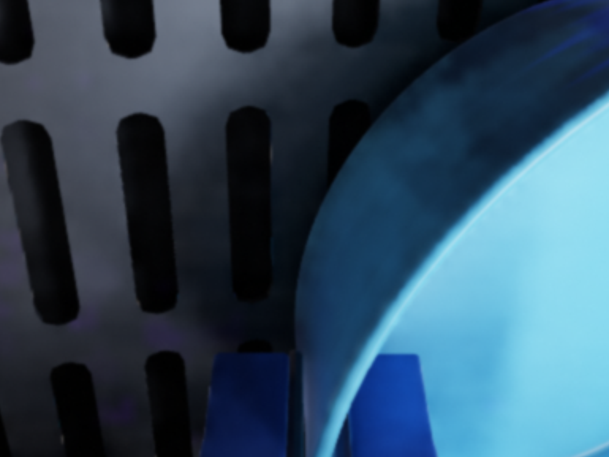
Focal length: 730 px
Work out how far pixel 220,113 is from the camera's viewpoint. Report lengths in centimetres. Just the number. 10.9
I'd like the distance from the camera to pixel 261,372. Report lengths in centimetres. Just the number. 9.4
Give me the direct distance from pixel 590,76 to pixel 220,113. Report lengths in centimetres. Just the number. 5.6
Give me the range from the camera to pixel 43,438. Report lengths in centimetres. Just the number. 13.2
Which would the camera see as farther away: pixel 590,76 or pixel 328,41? pixel 328,41
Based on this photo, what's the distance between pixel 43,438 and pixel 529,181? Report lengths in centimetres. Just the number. 9.6
